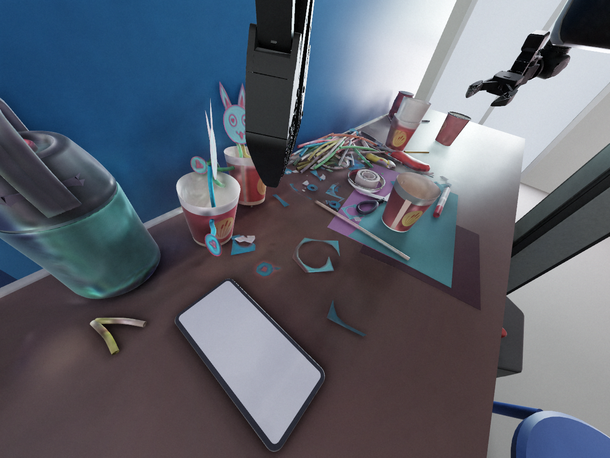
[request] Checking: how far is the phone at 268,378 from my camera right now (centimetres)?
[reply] approx. 20.2 cm
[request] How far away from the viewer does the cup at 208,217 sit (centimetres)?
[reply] approx. 25.4 cm
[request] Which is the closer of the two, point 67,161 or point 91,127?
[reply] point 67,161
